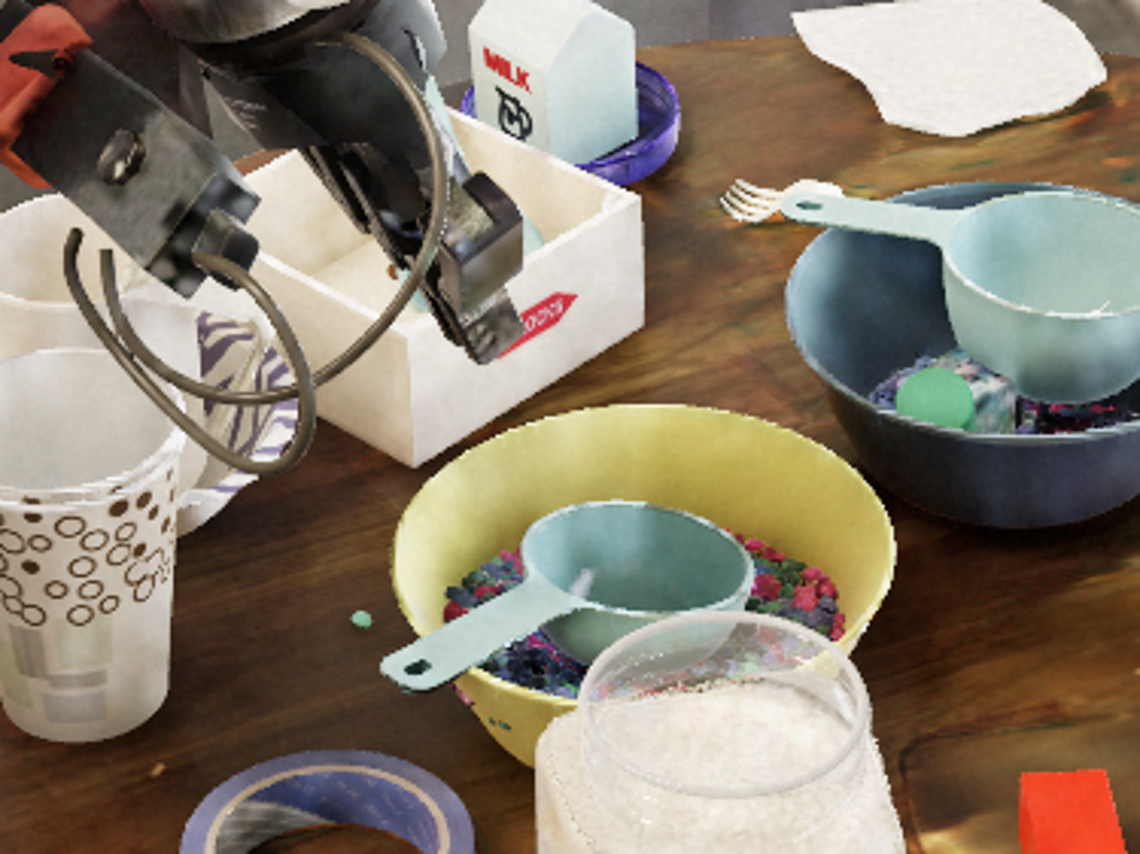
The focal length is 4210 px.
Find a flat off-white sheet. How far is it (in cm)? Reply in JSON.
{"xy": [1026, 74], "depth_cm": 183.9}
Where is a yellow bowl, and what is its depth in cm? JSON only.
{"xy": [801, 475], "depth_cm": 151.6}
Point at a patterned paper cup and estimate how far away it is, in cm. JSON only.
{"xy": [56, 606], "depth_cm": 145.2}
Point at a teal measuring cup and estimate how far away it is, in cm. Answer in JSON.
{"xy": [609, 554], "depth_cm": 151.1}
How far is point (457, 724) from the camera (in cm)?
149.6
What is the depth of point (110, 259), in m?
1.266
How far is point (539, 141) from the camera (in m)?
1.781
